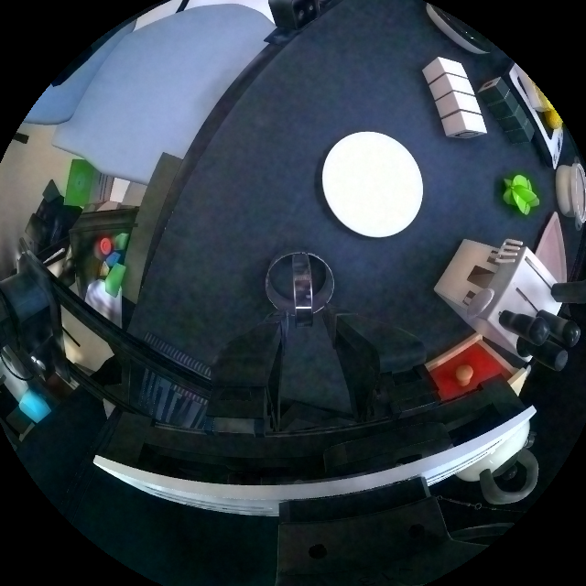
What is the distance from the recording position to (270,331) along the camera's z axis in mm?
101

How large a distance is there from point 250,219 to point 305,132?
0.314 feet

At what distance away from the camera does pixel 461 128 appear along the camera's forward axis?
12.7 cm

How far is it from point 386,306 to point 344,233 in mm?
92

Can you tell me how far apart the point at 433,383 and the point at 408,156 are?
7.68 inches

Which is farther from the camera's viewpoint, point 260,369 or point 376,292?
point 376,292

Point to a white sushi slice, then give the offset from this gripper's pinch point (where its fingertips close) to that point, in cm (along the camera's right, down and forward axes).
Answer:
(449,103), offset (15.0, -20.4, -2.5)

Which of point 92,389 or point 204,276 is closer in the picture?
point 204,276

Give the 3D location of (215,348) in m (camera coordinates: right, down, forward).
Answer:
(-0.088, 0.063, 0.235)

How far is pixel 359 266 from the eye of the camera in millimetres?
207

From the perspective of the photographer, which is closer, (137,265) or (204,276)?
(204,276)

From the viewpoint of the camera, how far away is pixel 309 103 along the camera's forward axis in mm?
149

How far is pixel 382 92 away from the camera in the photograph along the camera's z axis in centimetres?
14.2

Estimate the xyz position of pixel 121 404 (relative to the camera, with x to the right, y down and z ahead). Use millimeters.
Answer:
(-304, 197, 272)

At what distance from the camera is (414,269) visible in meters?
0.210

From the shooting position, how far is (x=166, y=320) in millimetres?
221

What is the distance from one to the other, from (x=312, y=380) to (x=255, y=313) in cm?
11.2

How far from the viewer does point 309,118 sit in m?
0.156

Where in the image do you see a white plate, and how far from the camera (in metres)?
(385, 198), 0.181 metres

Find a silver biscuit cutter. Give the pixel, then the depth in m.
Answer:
[304, 319], 0.143 m

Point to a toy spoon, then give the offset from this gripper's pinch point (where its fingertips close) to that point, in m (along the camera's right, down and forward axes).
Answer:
(479, 300), offset (0.130, -0.007, -0.025)
